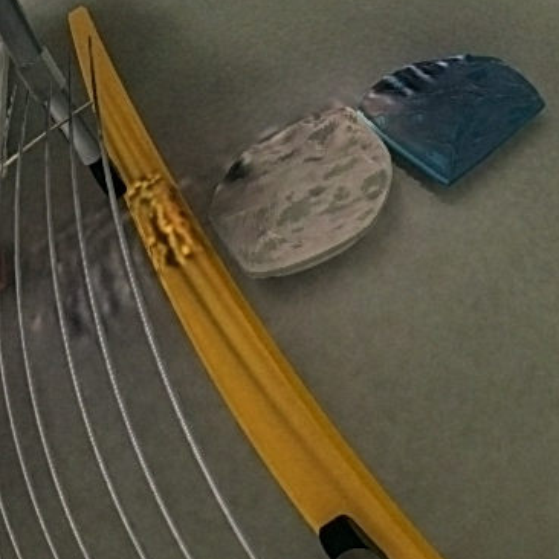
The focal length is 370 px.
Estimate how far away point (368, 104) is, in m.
0.29
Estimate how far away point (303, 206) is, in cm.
21.5
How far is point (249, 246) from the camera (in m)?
0.21
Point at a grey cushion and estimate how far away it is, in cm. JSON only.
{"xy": [292, 190], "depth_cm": 21.5}
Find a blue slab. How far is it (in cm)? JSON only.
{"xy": [454, 135], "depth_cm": 26.1}
